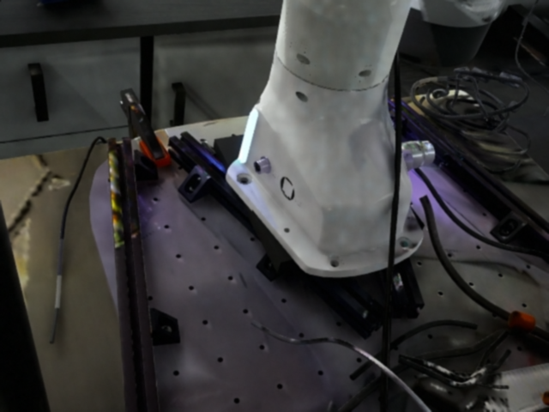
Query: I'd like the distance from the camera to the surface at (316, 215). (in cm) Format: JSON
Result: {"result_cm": 57.2}
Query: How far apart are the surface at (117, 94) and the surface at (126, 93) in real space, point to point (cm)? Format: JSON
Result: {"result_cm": 22.1}
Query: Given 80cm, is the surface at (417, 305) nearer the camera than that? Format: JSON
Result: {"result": true}
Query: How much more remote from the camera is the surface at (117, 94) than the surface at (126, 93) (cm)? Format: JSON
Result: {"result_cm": 20.9}
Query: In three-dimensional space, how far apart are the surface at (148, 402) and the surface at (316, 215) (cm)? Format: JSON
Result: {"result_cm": 21.8}
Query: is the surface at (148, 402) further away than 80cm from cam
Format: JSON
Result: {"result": false}
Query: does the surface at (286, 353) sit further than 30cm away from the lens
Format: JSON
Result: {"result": true}
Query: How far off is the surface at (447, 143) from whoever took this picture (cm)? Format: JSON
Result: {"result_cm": 77.0}
